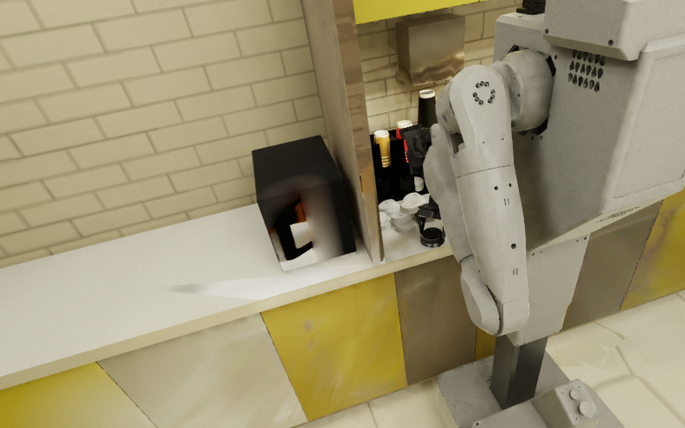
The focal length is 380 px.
Operator: Is the camera closer to the surface at (543,48) than to the black box near (302,201)?
Robot: yes
Operator: What's the depth to the surface at (571,311)?
Robot: about 170 cm
Operator: Checking: how far is the surface at (158,388) from my camera right now?
Robot: about 133 cm
Operator: Estimate how far from the lens the surface at (140,396) is.
Robot: about 132 cm
Operator: For this image, determine the depth of the surface at (415,209).
Robot: about 139 cm
Operator: The surface at (357,156) or the surface at (124,427): which one is farther away from the camera?
Robot: the surface at (124,427)
Operator: What's the straight distance from the surface at (124,427) over to the black box near (302,201)?
Robot: about 106 cm
Operator: In the actual world, the surface at (415,209) is how far from the surface at (357,156)?
Robot: about 44 cm
